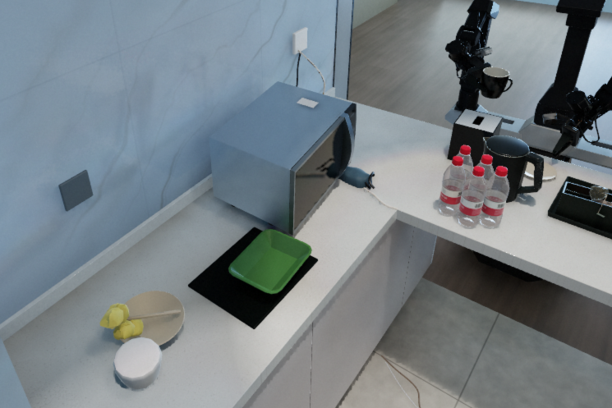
1. How wide is the microwave at 317,132, in centimetres? No need to be exact. Don't use digits.
forty-two centimetres
